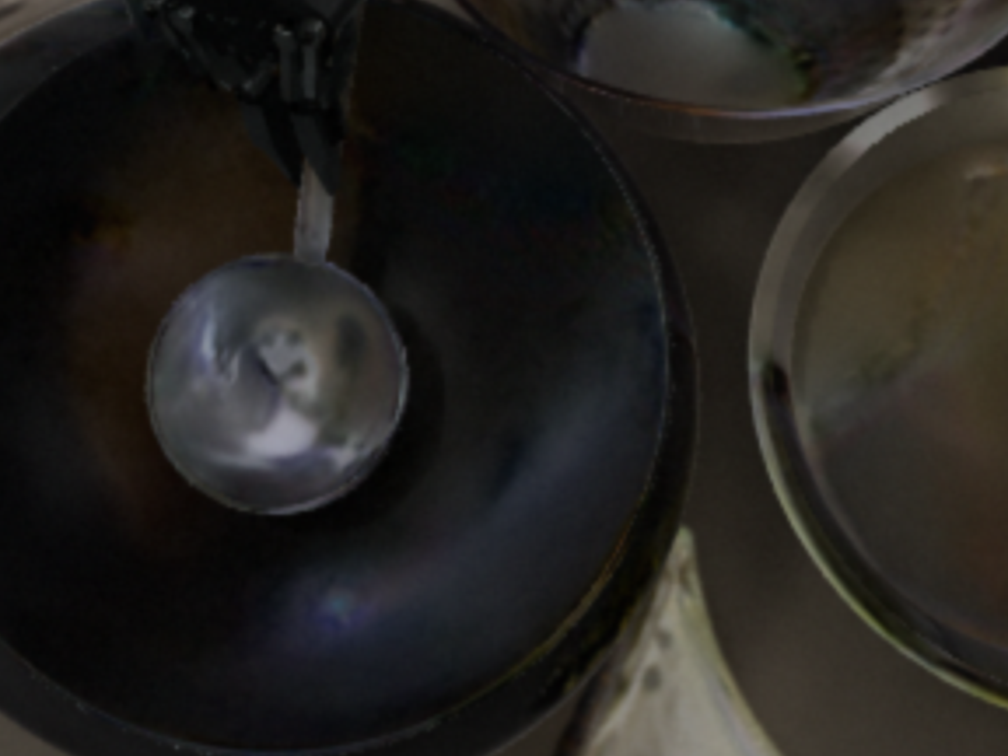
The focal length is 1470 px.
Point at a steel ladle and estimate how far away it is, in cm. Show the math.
Position in the image: (260, 428)
Edge pixels: (189, 478), (367, 287)
Size in pixels = √((367 − 189)² + (478 − 287)²) = 261 px
Actual size ≈ 12.0 cm
Depth = focal length × actual size ÷ size in pixels = 1470 × 12.0 ÷ 261 = 67.6 cm
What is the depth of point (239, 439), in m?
0.698
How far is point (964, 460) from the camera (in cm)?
73.1
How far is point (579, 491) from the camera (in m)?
0.641
